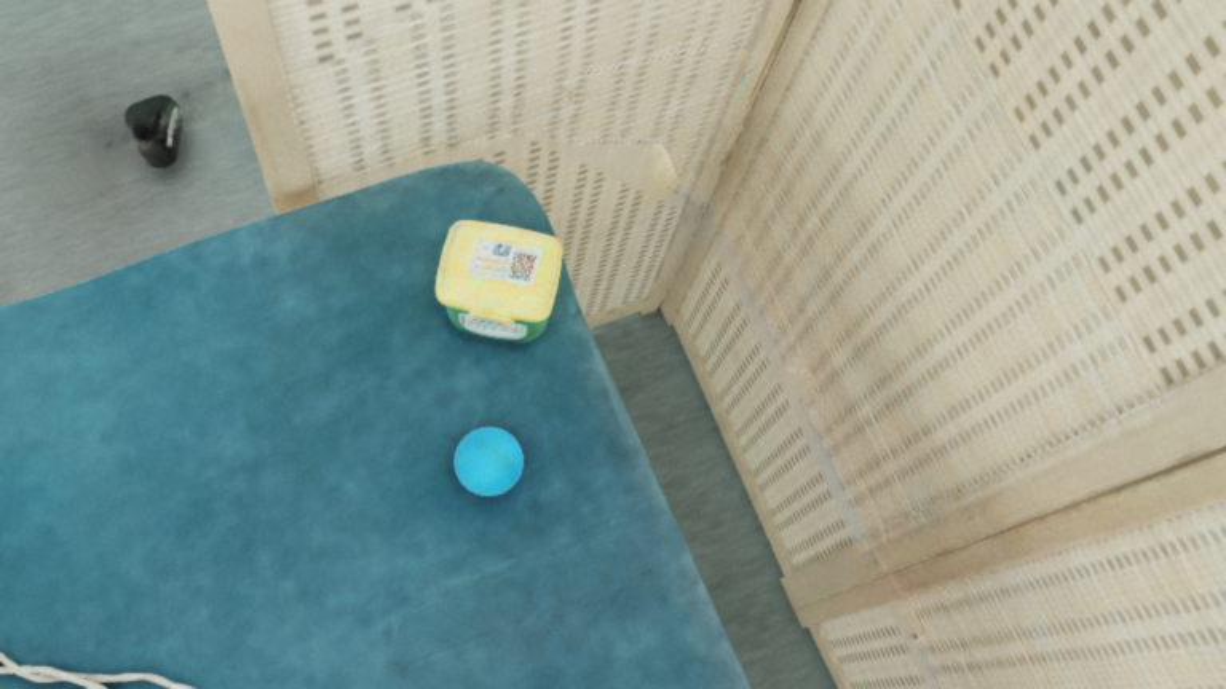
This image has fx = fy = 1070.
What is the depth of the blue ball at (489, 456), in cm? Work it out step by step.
Real span ≈ 5.0 cm
Opposite edges: (489, 427), (489, 496)
Span in the image = 496 − 427 = 69 px
Distance from the camera = focal length × real span ÷ span in the image = 1070 × 5.0 ÷ 69 = 77.5 cm
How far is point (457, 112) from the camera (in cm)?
91.6
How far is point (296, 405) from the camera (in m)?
0.819
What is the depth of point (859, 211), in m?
1.001
